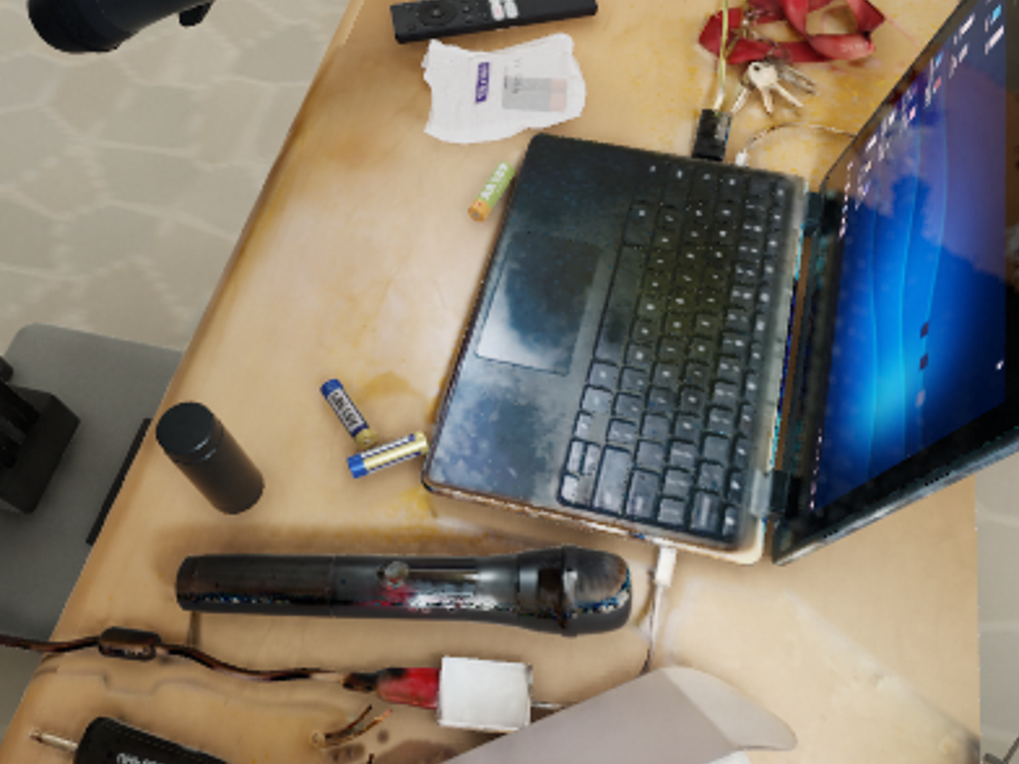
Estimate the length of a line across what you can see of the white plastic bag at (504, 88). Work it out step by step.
True size ≈ 12.0 cm
Opposite edges: (431, 92), (584, 85)
Size in the image = √((584 − 431)² + (92 − 85)²) = 153 px
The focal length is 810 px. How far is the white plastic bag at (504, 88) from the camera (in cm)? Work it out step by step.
Depth = focal length × true size ÷ size in the image = 810 × 12.0 ÷ 153 = 63.5 cm
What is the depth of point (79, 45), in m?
0.492
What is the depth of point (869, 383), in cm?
41.5
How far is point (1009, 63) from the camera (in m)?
0.379
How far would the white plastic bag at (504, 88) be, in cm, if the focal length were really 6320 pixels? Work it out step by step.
Depth = focal length × true size ÷ size in the image = 6320 × 12.0 ÷ 153 = 495.7 cm
